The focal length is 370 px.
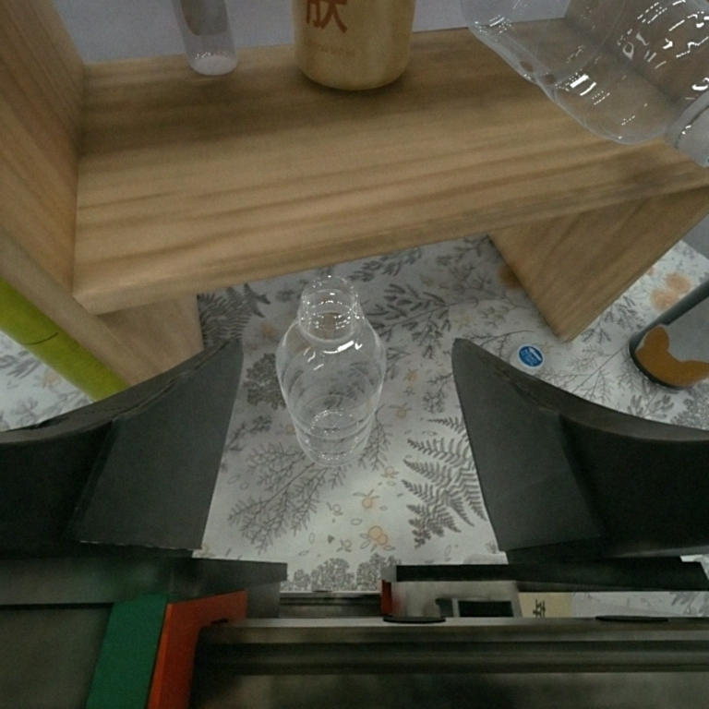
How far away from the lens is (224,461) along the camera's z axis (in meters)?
0.333

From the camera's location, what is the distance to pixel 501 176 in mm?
203

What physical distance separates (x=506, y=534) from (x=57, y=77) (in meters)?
0.296

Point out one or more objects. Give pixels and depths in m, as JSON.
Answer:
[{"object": "small clear bottle", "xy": [334, 392], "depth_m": 0.193}]

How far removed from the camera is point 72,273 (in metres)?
0.159

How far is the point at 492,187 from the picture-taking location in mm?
198

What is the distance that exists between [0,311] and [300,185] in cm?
18.7

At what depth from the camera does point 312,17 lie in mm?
208

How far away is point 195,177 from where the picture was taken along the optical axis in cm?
19.2

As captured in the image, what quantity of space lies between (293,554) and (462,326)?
11.05 inches

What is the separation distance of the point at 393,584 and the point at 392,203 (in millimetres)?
166

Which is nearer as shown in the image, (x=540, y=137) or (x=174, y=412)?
(x=174, y=412)

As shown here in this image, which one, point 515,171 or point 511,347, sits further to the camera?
point 511,347

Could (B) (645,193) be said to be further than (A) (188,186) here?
Yes

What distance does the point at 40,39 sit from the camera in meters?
0.187

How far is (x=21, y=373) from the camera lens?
366 mm

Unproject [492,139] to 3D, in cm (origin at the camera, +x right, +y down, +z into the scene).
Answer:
(8.2, -12.7, 22.0)

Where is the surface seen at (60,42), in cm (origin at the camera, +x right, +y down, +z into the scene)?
(-16.8, -17.9, 21.3)
